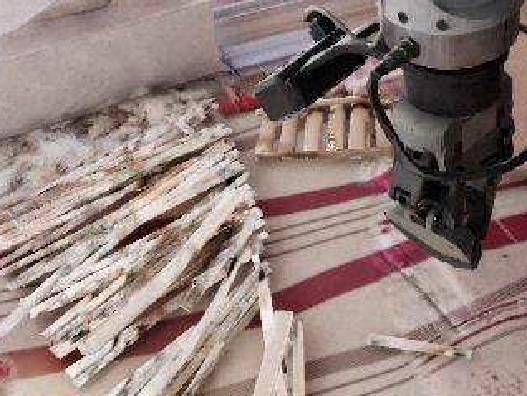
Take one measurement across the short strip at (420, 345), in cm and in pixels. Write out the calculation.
True span ~ 6.8 cm
Opposite edges: (366, 338), (472, 353)
Span in pixels = sqrt((472 - 366)**2 + (353 - 338)**2) = 107 px
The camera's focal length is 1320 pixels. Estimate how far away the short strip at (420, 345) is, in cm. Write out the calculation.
Depth = focal length * true span / span in pixels = 1320 * 6.8 / 107 = 83.9 cm
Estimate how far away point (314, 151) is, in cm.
97.7
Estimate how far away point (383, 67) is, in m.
0.69
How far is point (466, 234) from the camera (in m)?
0.79
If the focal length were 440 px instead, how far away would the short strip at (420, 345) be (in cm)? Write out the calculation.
Depth = focal length * true span / span in pixels = 440 * 6.8 / 107 = 28.0 cm
